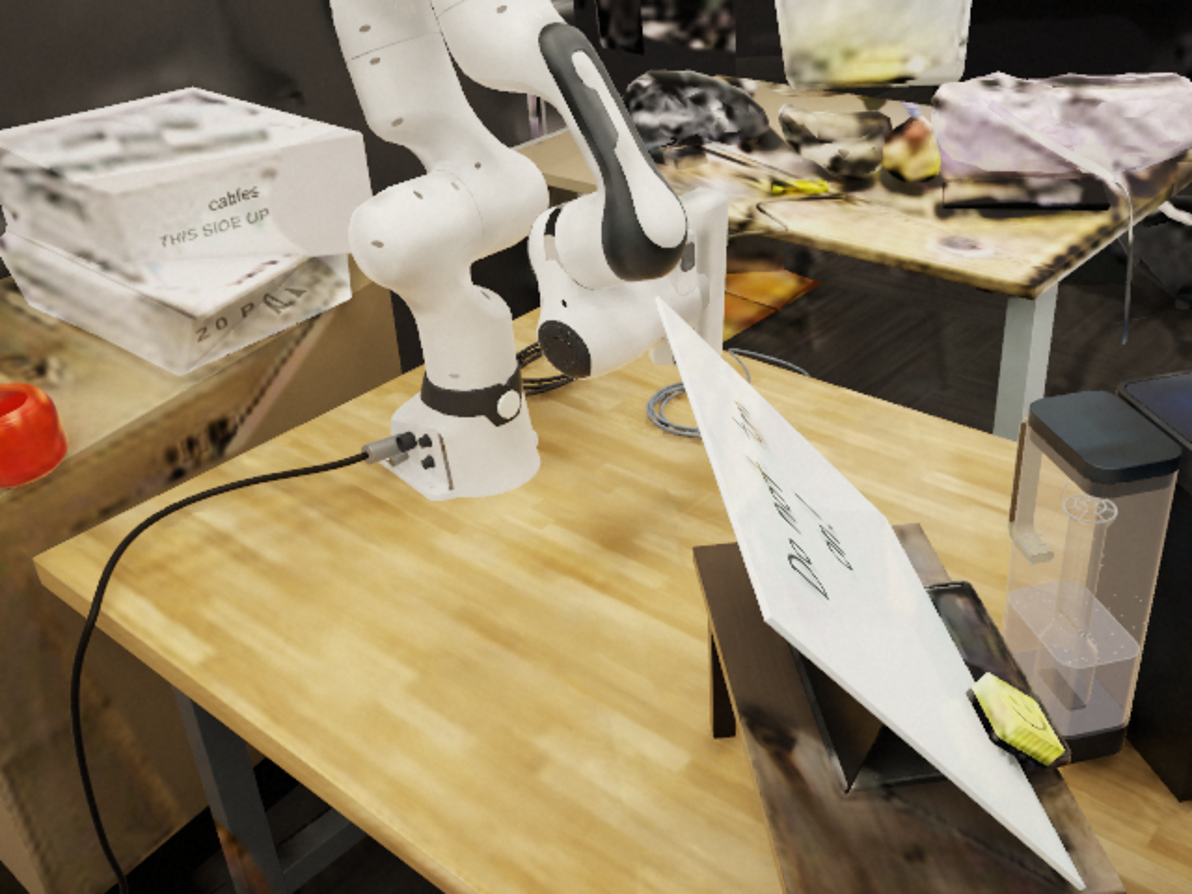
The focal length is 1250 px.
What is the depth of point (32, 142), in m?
1.892
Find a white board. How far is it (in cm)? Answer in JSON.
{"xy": [835, 606], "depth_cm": 72.7}
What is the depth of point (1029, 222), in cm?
196.7
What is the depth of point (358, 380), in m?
1.942
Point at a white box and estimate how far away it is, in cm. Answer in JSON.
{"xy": [284, 187], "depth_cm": 179.6}
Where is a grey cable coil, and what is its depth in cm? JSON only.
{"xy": [671, 390], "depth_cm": 171.7}
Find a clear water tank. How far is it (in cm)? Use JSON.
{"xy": [1070, 656], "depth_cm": 103.5}
